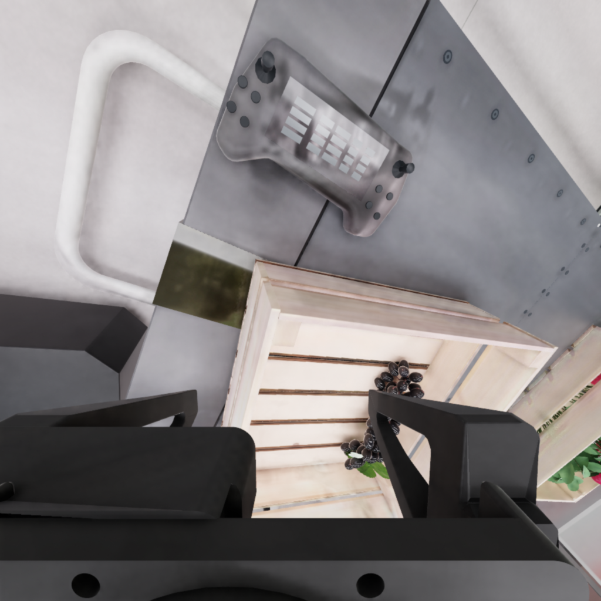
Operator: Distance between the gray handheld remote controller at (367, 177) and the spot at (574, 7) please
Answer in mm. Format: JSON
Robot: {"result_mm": 1106}
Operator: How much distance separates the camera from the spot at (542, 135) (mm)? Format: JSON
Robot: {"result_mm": 832}
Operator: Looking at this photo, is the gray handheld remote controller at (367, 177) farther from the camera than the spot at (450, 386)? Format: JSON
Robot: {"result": false}
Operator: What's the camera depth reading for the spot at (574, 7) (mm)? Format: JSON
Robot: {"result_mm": 684}
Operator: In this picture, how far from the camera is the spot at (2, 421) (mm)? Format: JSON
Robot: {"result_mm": 62}
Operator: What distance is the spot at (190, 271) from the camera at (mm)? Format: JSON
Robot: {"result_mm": 285}
